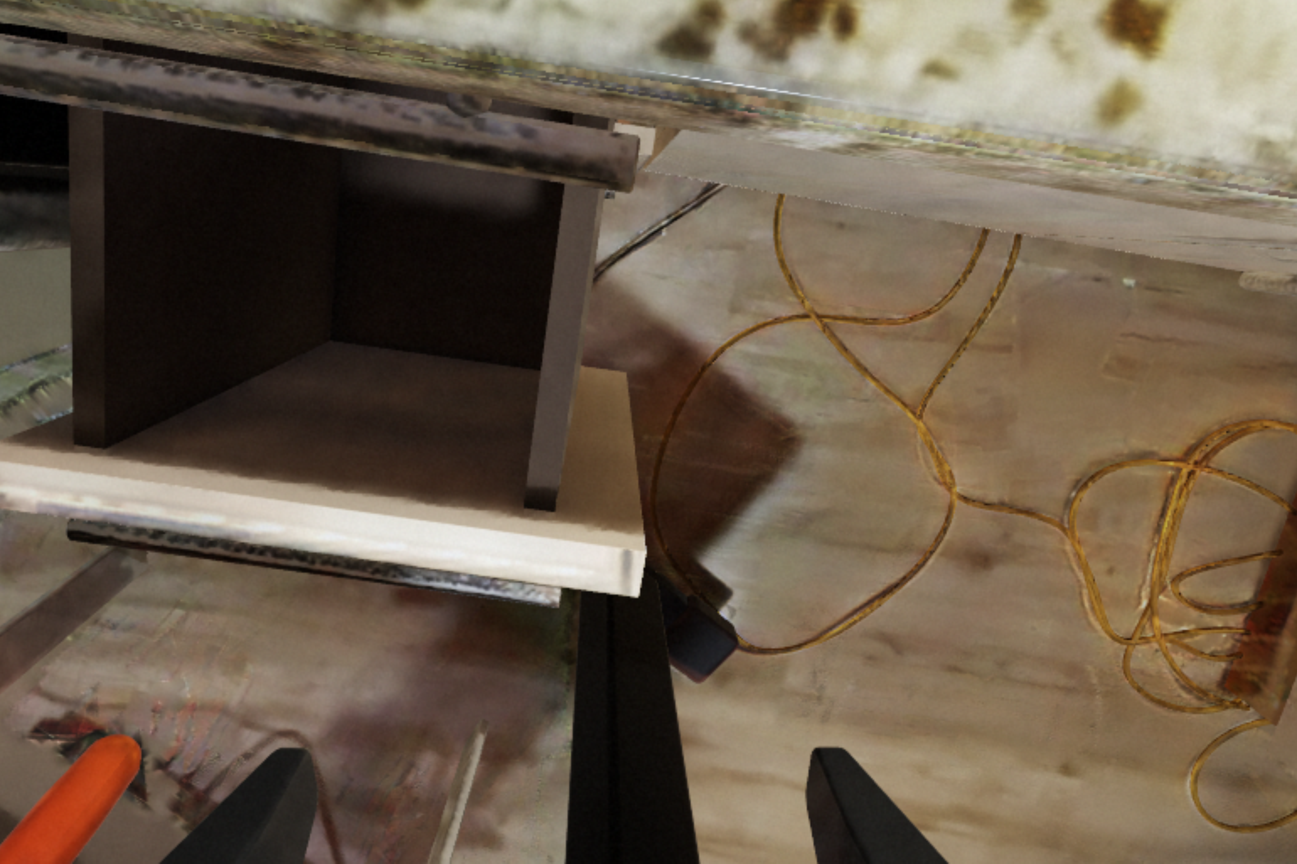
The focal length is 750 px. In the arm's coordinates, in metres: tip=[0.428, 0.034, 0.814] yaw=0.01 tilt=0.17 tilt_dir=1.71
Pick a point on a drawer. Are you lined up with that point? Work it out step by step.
Drawer: pixel (403, 118)
Going straight down, the gripper lands at: (604, 269)
Error right in the picture ~ -0.036 m
Error up in the picture ~ 0.092 m
Picture right, in the arm's axes = (cos(yaw), sin(yaw)) = (cos(0.01), sin(0.01)) = (1.000, 0.010)
Picture up, in the arm's axes = (-sin(yaw), cos(yaw)) = (-0.010, 1.000)
Move = error right * picture right + error up * picture up = -0.036 * (1.000, 0.010) + 0.092 * (-0.010, 1.000) = (-0.037, 0.092) m
Goal = tip + move = (0.428, 0.034) + (-0.037, 0.092) = (0.391, 0.126) m
Distance to move = sqrt((-0.037)**2 + 0.092**2) = 0.099 m
Lined up (within 0.02 m)? 0.099 >= 0.02, so no
